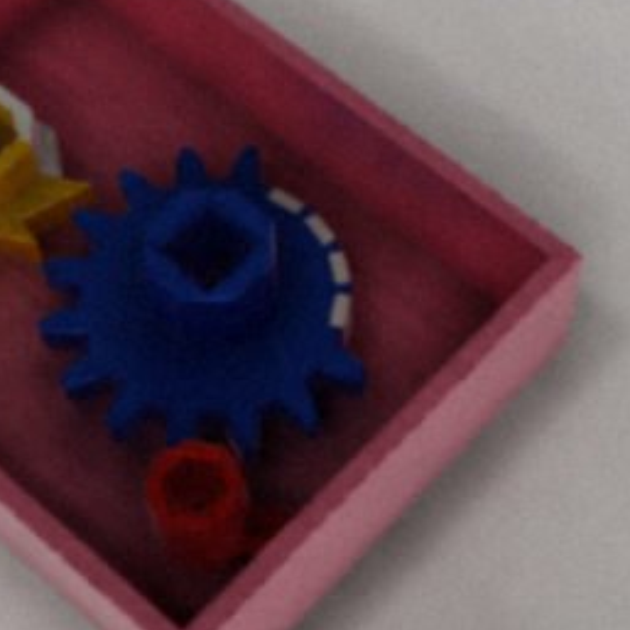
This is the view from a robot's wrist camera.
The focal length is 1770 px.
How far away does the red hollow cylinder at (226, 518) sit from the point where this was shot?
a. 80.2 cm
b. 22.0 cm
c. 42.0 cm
b.

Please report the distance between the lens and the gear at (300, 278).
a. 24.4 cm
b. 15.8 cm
a.

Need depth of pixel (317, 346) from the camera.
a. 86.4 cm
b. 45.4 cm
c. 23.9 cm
c.

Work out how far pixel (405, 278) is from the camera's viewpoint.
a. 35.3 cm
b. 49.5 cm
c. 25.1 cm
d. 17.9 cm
c.

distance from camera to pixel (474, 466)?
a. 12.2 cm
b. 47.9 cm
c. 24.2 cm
c.

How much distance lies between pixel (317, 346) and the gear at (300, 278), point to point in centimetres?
1.1 cm.

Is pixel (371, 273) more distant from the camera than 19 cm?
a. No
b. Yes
b.

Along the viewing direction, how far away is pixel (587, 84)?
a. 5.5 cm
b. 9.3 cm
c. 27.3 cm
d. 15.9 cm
c.

